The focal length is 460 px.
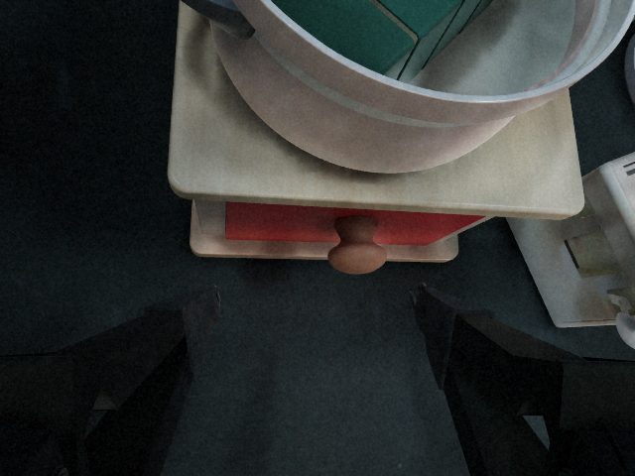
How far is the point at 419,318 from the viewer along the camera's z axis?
141mm

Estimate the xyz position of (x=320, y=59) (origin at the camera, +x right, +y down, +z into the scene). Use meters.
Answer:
(0.001, -0.037, 0.095)

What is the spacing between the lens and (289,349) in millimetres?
242

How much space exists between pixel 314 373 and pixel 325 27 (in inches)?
7.00

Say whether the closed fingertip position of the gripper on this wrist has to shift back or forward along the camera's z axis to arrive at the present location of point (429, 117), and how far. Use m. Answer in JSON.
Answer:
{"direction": "back", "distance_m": 0.045}

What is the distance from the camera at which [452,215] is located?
0.198m

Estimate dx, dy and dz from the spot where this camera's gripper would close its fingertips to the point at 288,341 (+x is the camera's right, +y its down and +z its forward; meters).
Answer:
(-0.015, 0.035, 0.094)

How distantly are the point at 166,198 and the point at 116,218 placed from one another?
0.027 metres

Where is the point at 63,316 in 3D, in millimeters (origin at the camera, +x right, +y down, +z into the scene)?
(-124, 39, 224)

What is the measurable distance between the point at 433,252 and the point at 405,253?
1.7cm

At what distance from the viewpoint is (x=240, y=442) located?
8.93 inches

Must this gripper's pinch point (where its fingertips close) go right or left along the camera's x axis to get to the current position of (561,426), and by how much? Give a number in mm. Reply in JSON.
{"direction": "right", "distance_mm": 41}

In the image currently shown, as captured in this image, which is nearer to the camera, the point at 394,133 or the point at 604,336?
the point at 394,133

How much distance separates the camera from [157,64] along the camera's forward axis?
0.863 ft

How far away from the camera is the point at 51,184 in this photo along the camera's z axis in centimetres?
23.6

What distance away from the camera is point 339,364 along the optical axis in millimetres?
245

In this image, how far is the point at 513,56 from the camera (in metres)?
0.167

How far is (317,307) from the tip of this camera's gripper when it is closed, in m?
0.103

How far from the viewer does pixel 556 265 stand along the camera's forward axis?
25.2 cm

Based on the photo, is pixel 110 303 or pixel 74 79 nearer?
pixel 110 303

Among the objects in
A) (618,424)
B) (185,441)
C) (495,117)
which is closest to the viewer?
(618,424)

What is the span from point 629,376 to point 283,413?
0.187 meters

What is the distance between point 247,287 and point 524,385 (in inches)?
6.98

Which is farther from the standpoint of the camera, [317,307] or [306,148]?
[317,307]

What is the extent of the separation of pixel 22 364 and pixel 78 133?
0.669ft

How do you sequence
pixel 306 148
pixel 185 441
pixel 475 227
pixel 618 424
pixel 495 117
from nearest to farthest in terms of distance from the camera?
pixel 618 424 < pixel 495 117 < pixel 306 148 < pixel 185 441 < pixel 475 227

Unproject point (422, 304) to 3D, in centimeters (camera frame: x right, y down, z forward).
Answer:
(3.2, 2.0, 13.9)
